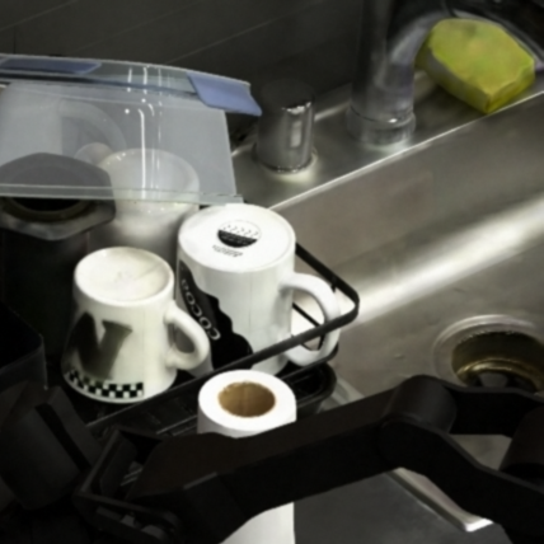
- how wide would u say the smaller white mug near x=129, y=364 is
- 0.3 feet
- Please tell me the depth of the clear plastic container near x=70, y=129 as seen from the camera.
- 10.3 feet
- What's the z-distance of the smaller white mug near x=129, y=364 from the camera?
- 10.3 feet
